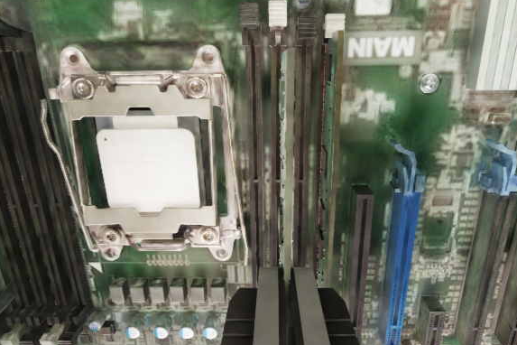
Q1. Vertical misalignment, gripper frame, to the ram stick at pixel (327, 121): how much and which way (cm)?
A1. 4.1cm up.

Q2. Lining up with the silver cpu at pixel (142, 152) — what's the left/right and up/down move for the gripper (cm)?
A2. That's 5.9cm left and 2.6cm up.

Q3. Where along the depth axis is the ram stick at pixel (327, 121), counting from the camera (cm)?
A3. About 11.9cm.

